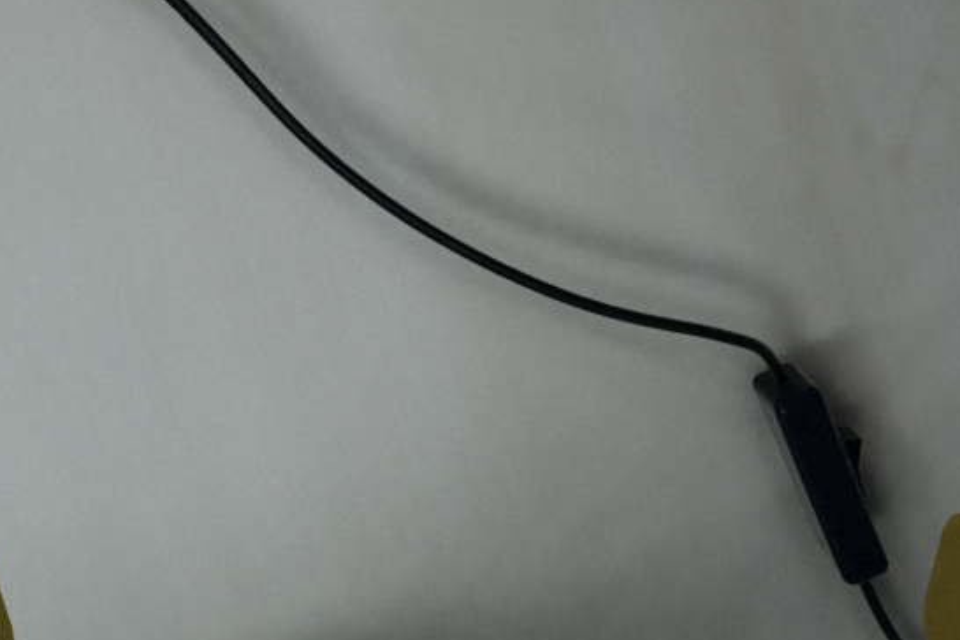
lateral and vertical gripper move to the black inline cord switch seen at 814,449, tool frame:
10.0 centimeters to the right and 12.9 centimeters down
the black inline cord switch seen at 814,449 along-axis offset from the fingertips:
16.6 centimeters
